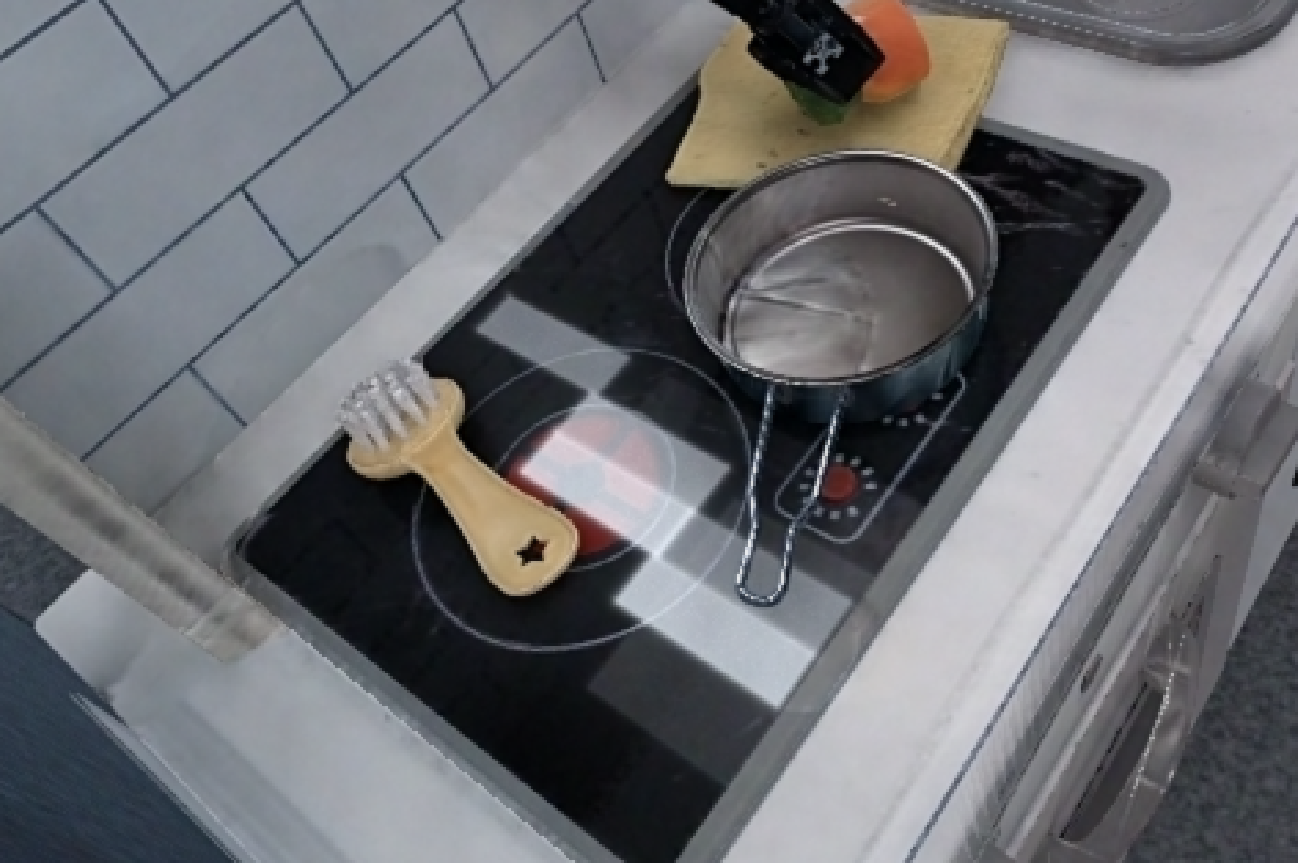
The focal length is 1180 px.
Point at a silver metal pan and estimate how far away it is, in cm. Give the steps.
Position in the image: (886, 325)
Edge pixels: (687, 261), (887, 416)
Size in the image = √((887 − 687)² + (416 − 261)²) = 253 px
Actual size ≈ 8.1 cm
Depth = focal length × actual size / size in the image = 1180 × 8.1 / 253 = 37.8 cm
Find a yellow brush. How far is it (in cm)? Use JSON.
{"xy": [482, 498], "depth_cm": 36.5}
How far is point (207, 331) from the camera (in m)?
0.390
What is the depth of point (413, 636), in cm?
34.5
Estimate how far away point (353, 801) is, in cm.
32.2
